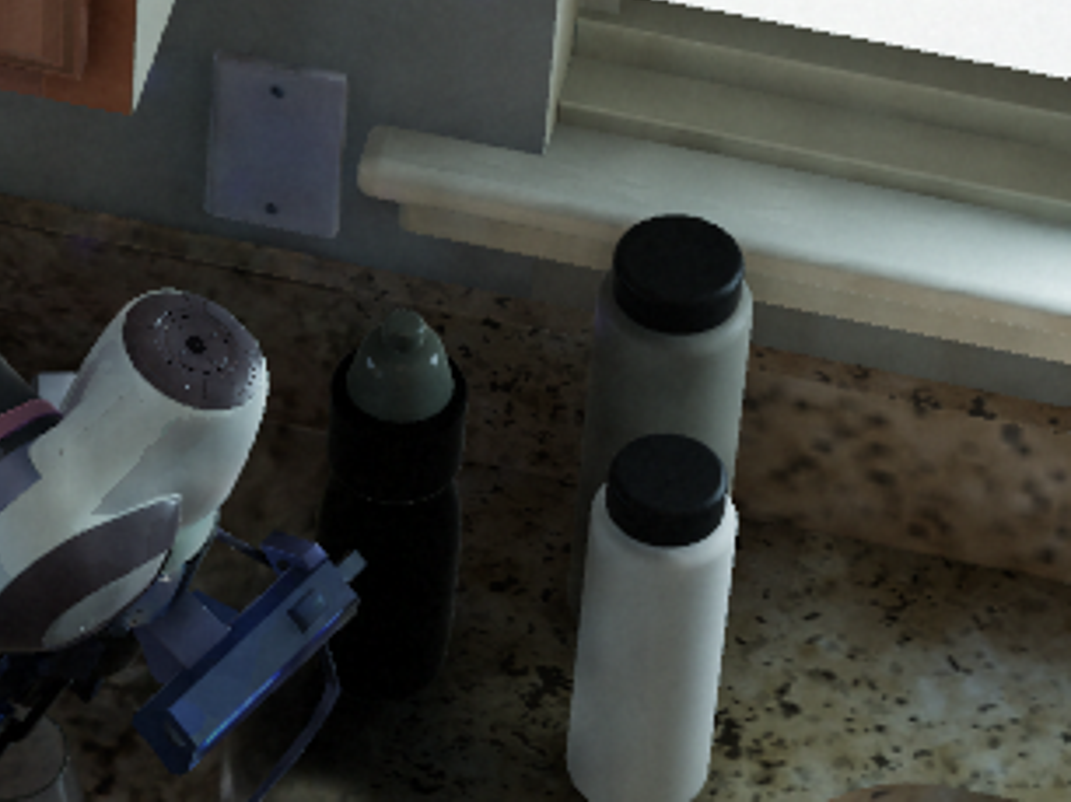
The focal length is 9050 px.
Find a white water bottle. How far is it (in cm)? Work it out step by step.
Pixel: (673, 600)
Endpoints: (577, 640), (720, 656)
Apparent span = sqrt((720 - 577)**2 + (656 - 640)**2) = 144 px
True span ~ 6.9 cm
Distance from the camera = focal length * true span / apparent span = 9050 * 6.9 / 144 = 433.6 cm
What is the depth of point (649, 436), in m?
4.323
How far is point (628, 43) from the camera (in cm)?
448.7
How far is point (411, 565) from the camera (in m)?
4.410
